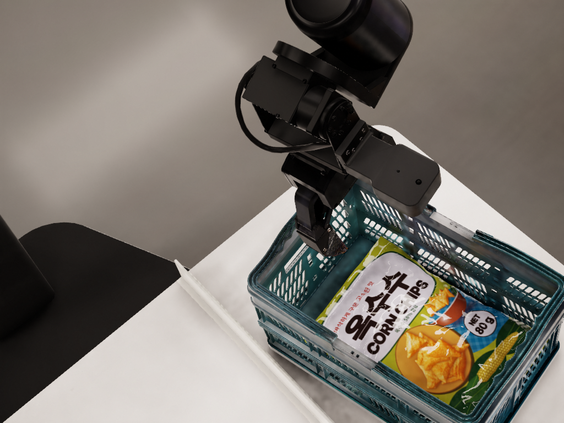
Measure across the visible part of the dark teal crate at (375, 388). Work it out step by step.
Physical span ~ 34.6 cm
Edge pixels: (284, 225), (533, 388)
Apparent span = sqrt((533 - 284)**2 + (388 - 225)**2) = 298 px
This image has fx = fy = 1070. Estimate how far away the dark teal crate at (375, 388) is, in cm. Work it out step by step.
Distance = focal length * physical span / apparent span = 1070 * 34.6 / 298 = 124.2 cm
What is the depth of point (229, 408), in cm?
129.5
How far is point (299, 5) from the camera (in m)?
0.907
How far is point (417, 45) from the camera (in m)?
2.492
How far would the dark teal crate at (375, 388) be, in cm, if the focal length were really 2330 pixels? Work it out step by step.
Distance = focal length * physical span / apparent span = 2330 * 34.6 / 298 = 270.5 cm
